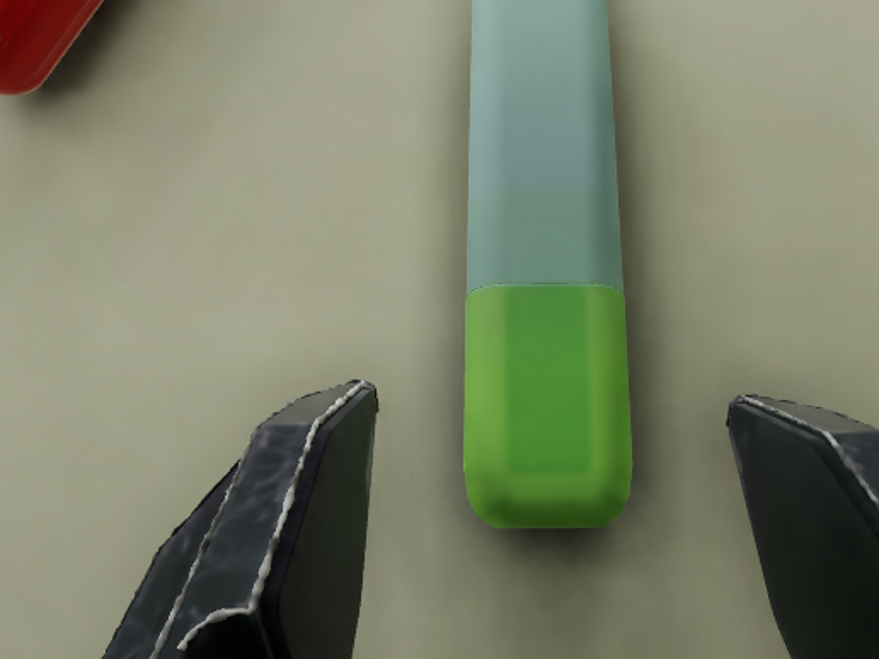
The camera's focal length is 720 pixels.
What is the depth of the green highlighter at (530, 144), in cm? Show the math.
Actual size: about 2.5 cm
Edge pixels: (468, 144), (614, 144)
Apparent size = 614 - 468 = 146 px
Distance from the camera = focal length * actual size / apparent size = 720 * 2.5 / 146 = 12.3 cm
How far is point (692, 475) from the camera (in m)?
0.12
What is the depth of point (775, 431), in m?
0.09
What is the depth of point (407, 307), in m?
0.13
